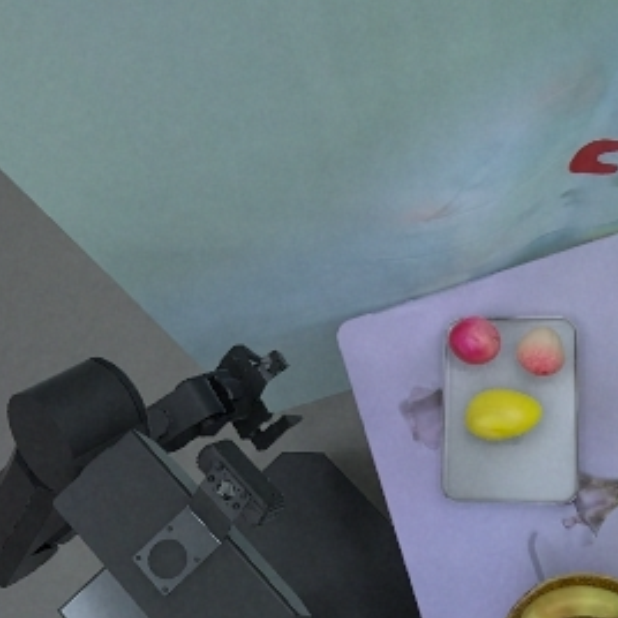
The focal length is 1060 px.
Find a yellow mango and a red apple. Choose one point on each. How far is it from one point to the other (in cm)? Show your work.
Yellow mango: at (508, 404), depth ≈ 163.5 cm
Red apple: at (466, 335), depth ≈ 163.7 cm
Difference in the image plane ≈ 12.4 cm
Depth difference = 163.7 − 163.5 = 0.2 cm
Distance = √(difference in the image plane² + depth difference²) = √(12.4² + 0.2²) = 12.4 cm
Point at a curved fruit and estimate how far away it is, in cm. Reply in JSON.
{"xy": [563, 600], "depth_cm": 156.6}
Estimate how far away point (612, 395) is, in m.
1.679
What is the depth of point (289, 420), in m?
1.511
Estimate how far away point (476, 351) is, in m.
1.636
